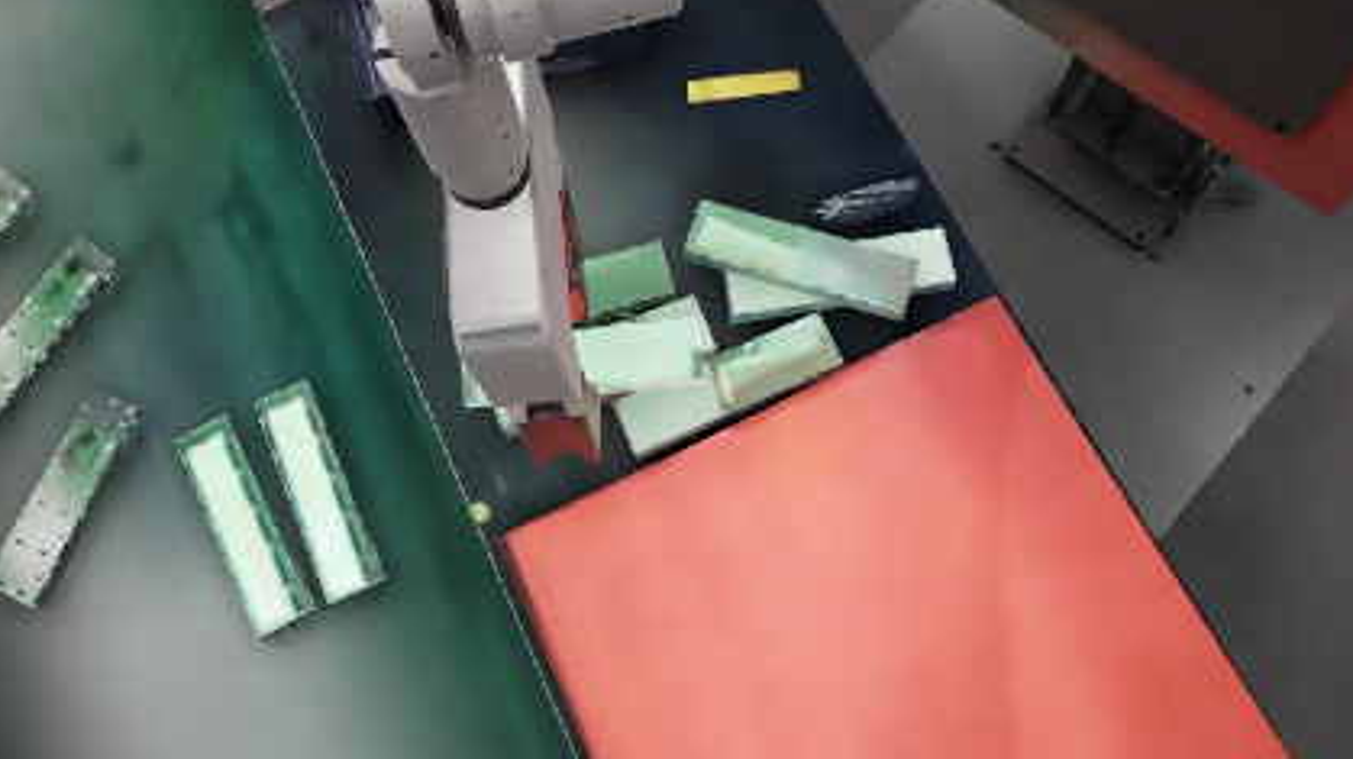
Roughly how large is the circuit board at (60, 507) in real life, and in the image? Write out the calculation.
Physical size ≈ 15.8 cm
Edges: (12, 597), (119, 400)
Size in the image = √((119 − 12)² + (597 − 400)²) = 224 px
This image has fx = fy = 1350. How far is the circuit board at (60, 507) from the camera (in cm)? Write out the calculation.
Depth = focal length × physical size / size in the image = 1350 × 15.8 / 224 = 95.2 cm
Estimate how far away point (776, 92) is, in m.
1.050
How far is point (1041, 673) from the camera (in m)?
0.862
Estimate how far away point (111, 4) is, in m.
1.160
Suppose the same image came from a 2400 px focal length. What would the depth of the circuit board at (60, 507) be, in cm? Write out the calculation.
Depth = focal length × physical size / size in the image = 2400 × 15.8 / 224 = 169.3 cm
